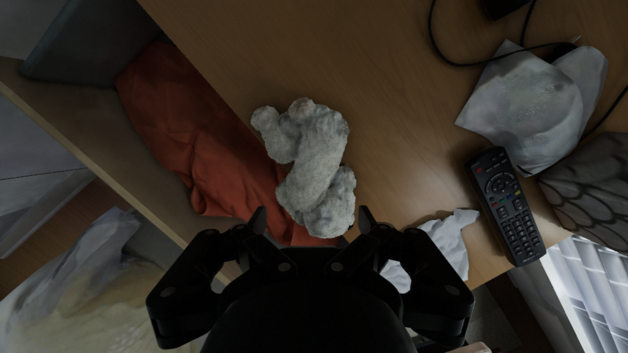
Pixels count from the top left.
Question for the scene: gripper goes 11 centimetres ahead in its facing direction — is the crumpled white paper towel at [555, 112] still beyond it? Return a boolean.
false
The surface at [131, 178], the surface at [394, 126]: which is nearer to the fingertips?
The surface at [394, 126], it's closer.
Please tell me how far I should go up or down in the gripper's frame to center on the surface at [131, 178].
Move 1.8 centimetres down.
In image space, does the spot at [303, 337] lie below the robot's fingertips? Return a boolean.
True.
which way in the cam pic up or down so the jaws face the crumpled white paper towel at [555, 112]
That's a move up.
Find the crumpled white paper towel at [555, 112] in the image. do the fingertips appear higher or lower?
In the image, the fingertips appear lower than the crumpled white paper towel at [555, 112].
